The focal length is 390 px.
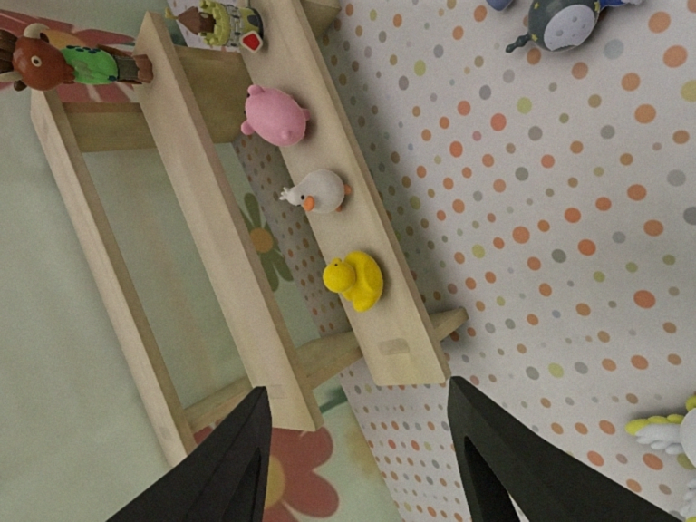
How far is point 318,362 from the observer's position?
0.966 ft

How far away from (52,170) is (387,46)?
278mm

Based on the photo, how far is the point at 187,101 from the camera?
255 mm

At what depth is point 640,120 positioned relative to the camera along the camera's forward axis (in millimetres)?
184

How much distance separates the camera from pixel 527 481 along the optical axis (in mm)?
63

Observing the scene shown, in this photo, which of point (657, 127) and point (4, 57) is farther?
point (4, 57)

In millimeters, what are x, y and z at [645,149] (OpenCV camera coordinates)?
(142, -53, 185)

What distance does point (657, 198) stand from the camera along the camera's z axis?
187 millimetres

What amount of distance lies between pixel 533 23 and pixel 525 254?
12.3 centimetres

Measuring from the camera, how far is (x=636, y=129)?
0.185 m

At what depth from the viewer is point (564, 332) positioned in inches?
9.24

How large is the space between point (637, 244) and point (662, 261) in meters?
0.013

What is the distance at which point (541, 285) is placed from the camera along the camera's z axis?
0.775ft

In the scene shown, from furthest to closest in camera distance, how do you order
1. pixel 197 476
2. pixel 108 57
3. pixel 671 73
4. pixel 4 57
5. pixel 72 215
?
pixel 72 215, pixel 108 57, pixel 4 57, pixel 671 73, pixel 197 476

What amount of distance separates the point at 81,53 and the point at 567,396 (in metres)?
0.373

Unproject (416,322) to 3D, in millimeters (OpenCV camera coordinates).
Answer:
(43, 39, 246)
